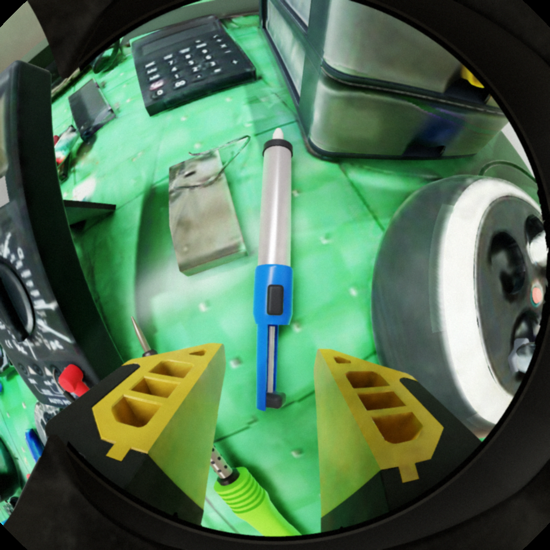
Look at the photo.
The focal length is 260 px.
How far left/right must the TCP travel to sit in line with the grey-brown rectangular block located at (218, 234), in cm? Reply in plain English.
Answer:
It comes to 3.4 cm to the left.
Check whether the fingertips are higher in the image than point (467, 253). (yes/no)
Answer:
No.
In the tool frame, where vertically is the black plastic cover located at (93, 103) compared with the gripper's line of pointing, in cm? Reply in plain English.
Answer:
Moving 16.0 cm up aligns it.
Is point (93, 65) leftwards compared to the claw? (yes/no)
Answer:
Yes.
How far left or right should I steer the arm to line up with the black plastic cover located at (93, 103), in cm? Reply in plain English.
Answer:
Close to 21.5 cm to the left.
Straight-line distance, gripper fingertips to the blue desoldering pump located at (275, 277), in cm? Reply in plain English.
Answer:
It measures 5.6 cm.
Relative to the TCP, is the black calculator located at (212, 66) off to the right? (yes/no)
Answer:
No.
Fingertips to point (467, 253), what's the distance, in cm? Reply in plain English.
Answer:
Approximately 11.1 cm.
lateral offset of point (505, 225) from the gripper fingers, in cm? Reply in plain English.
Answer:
Looks like 14.1 cm to the right.
